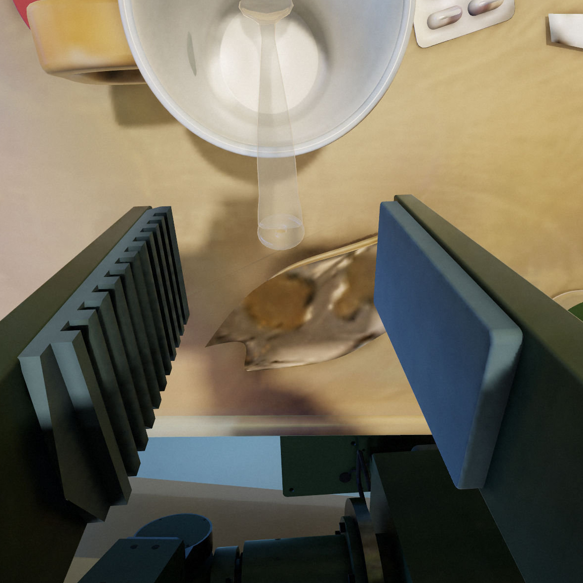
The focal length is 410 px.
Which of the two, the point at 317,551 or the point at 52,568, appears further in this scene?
the point at 317,551

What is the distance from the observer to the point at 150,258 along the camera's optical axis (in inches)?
2.58

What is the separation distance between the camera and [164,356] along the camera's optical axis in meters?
0.069

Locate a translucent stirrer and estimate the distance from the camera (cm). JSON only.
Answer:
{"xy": [273, 195], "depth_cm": 11.7}

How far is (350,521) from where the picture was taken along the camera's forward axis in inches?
18.34

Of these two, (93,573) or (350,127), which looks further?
(93,573)

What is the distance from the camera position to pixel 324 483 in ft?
3.151

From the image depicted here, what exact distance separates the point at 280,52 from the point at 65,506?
24.6cm

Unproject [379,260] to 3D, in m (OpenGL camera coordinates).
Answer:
(0.017, 0.006, -0.081)

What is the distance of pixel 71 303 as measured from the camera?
4.6 cm

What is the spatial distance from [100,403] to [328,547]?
489 mm

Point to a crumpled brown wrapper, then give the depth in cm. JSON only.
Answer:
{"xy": [268, 321], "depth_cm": 26.5}

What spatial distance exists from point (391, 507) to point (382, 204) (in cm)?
46.4

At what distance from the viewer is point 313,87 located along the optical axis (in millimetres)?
238

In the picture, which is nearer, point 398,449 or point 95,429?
point 95,429

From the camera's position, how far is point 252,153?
13.8 centimetres

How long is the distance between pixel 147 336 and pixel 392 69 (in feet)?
0.380

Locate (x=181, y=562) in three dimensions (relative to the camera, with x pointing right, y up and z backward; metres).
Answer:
(-0.104, -0.257, -0.396)

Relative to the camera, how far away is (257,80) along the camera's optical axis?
23.6 centimetres
